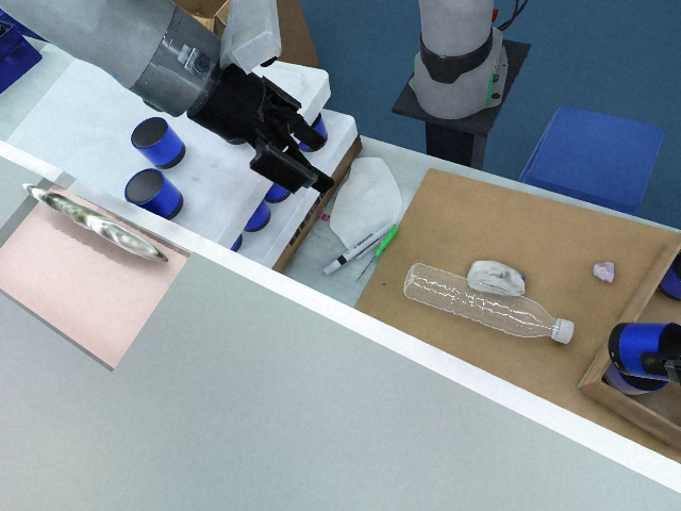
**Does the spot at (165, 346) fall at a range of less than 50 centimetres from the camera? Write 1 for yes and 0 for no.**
1

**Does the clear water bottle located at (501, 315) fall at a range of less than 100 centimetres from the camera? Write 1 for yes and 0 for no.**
1

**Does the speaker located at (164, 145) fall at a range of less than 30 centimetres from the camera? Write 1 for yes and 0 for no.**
0

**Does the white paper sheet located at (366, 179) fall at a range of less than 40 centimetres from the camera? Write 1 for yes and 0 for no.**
0

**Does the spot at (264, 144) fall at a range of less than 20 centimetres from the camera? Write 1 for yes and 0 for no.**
0

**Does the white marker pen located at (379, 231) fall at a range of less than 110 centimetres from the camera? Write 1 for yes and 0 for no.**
1

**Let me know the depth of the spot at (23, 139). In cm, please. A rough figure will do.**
75 centimetres

